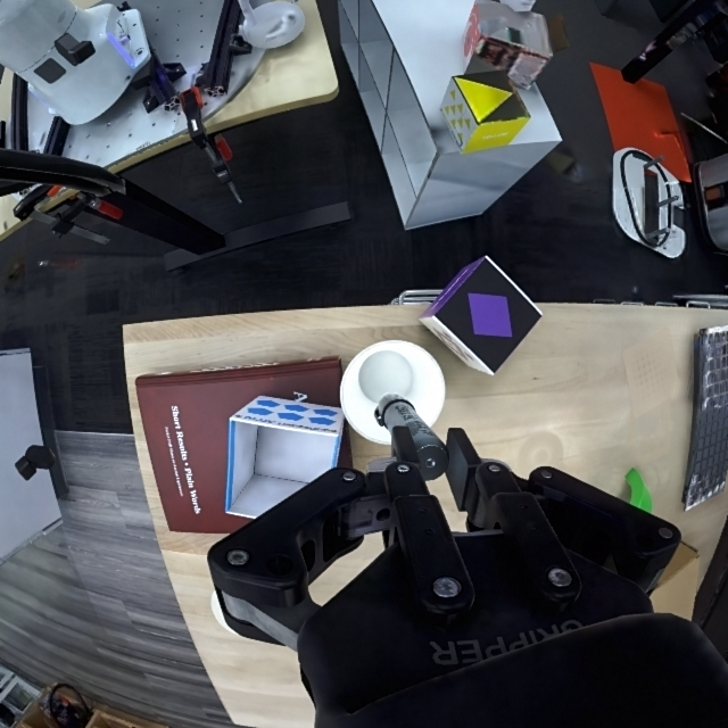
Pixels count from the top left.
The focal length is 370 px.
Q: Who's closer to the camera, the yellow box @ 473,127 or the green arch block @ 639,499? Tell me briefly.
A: the green arch block
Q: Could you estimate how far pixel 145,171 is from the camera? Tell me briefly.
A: I'd estimate 1.210 m.
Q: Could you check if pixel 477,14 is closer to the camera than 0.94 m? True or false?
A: true
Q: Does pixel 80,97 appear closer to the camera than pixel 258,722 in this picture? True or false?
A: true
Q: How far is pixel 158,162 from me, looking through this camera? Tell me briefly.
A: The depth is 1.208 m.
